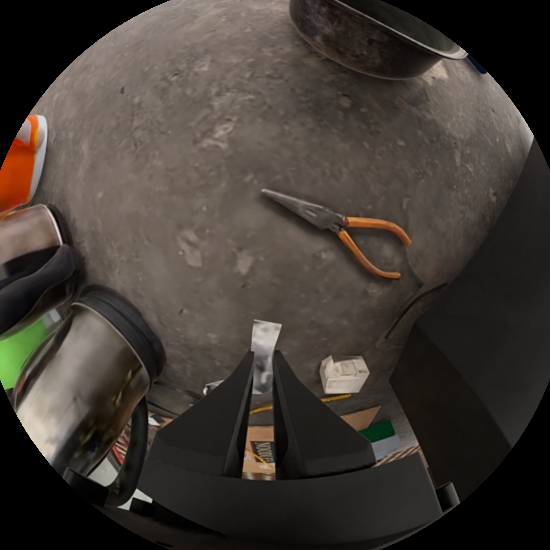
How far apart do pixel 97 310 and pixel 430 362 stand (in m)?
0.337

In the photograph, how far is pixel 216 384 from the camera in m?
0.114

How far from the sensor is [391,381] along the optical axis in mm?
185

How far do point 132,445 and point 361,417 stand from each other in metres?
0.383

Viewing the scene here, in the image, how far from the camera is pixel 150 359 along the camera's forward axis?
199mm

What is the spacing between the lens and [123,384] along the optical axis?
0.151 metres

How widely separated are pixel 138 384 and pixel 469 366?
12.54 inches

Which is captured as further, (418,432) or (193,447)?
(418,432)

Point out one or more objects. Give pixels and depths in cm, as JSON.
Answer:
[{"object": "white adapter block", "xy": [346, 370], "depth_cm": 20.5}, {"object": "pale grey rectangular packet", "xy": [384, 445], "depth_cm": 25.7}, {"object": "green block", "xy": [380, 428], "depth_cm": 29.6}, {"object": "orange-handled needle-nose pliers", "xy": [300, 205], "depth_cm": 15.4}]

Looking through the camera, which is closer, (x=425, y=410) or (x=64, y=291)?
(x=425, y=410)

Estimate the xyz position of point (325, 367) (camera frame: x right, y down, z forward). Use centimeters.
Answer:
(6.0, 11.0, 21.9)

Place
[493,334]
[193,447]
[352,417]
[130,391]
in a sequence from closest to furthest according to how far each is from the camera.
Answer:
[193,447] → [493,334] → [130,391] → [352,417]

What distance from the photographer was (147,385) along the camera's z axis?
0.639ft

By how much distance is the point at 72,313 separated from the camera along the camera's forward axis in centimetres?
15.3

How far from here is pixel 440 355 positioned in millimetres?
117

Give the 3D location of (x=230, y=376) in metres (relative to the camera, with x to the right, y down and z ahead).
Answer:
(-0.017, 0.039, 0.071)

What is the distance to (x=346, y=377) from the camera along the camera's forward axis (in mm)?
201

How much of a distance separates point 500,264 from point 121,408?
1.301ft
